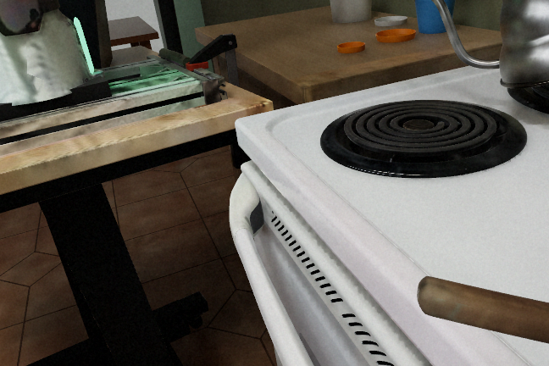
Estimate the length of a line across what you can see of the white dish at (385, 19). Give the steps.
Actual size ≈ 9.1 cm
Edge pixels: (374, 21), (407, 21)
Size in the image = 407 − 374 = 33 px
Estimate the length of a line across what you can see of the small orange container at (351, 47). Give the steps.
Actual size ≈ 5.8 cm
Edge pixels: (337, 47), (365, 47)
Size in the image = 365 − 337 = 28 px
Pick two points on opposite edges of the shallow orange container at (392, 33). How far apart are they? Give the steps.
Actual size ≈ 8.4 cm
Edge pixels: (376, 36), (414, 36)
Size in the image = 414 − 376 = 38 px
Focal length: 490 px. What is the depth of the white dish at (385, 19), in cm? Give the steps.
Depth = focal length × actual size / size in the image = 490 × 9.1 / 33 = 135.1 cm
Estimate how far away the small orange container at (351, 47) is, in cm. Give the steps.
Depth = focal length × actual size / size in the image = 490 × 5.8 / 28 = 101.5 cm
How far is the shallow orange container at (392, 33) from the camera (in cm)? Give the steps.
Depth = focal length × actual size / size in the image = 490 × 8.4 / 38 = 108.3 cm
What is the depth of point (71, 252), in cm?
77.3
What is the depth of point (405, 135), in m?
0.443
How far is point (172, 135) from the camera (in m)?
0.681
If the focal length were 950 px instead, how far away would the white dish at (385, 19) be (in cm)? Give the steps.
Depth = focal length × actual size / size in the image = 950 × 9.1 / 33 = 262.0 cm
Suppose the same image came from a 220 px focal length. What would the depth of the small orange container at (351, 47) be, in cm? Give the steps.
Depth = focal length × actual size / size in the image = 220 × 5.8 / 28 = 45.6 cm
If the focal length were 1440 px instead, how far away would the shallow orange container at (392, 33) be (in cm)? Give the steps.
Depth = focal length × actual size / size in the image = 1440 × 8.4 / 38 = 318.3 cm
